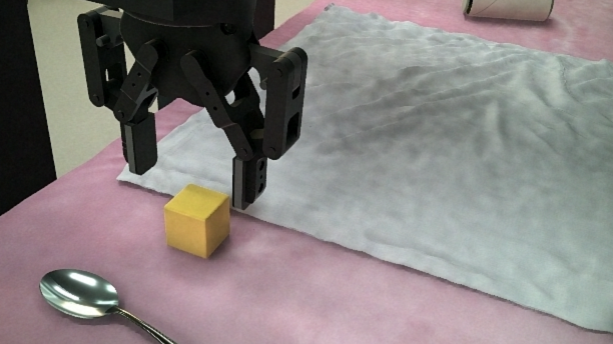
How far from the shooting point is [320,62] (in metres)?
0.698

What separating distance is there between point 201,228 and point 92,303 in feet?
0.254

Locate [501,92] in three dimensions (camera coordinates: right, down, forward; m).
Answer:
(0.196, -0.080, 0.660)

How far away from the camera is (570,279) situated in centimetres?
42.3

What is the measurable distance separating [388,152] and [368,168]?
0.034 meters

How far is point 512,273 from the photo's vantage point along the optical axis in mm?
425

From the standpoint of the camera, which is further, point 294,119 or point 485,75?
point 485,75

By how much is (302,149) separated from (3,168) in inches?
12.01

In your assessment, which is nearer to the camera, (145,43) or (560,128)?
(145,43)

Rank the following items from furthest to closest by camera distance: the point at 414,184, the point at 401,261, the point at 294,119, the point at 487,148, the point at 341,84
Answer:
the point at 341,84 → the point at 487,148 → the point at 414,184 → the point at 401,261 → the point at 294,119

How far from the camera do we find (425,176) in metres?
0.519

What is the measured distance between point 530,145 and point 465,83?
127 mm

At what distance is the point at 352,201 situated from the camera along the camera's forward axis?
1.591 ft

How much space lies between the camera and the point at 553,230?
18.40 inches

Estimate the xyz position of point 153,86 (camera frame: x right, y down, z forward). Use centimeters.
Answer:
(-8.9, -5.0, 38.4)

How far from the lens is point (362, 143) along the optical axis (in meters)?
0.556

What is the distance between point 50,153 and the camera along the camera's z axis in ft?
2.259
